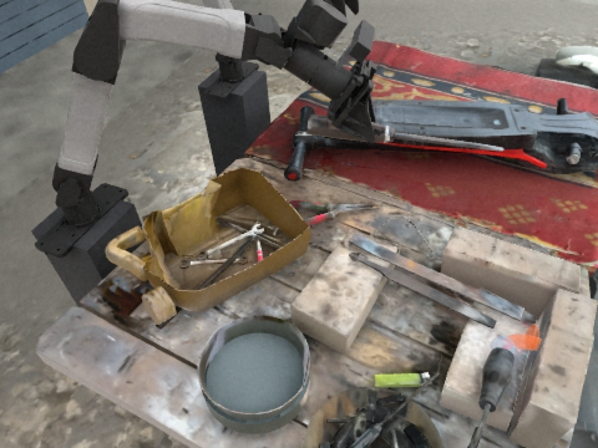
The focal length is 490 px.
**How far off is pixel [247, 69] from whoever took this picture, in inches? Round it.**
Approx. 55 inches

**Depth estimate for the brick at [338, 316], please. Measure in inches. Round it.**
Approx. 28 inches

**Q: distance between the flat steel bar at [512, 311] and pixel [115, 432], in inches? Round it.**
Approx. 49 inches

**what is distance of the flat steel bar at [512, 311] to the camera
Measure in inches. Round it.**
Approx. 28 inches

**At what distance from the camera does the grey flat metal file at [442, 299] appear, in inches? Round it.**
Approx. 29 inches

